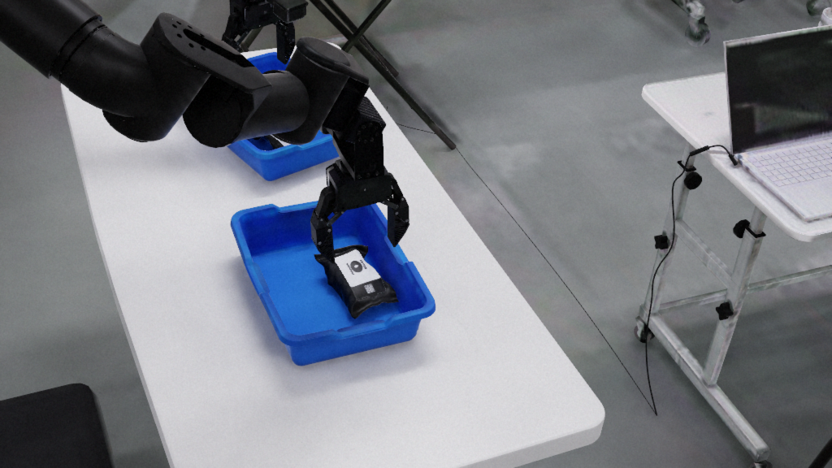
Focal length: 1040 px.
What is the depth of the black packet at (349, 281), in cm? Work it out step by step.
Physical span ≈ 7.0 cm
Opposite edges: (335, 290), (373, 267)
Apparent span = √((373 − 335)² + (290 − 267)²) = 44 px
Depth = focal length × physical span / apparent span = 1040 × 7.0 / 44 = 165.5 cm
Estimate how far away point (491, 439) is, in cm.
143.5
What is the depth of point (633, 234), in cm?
310.1
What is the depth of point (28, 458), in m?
1.98
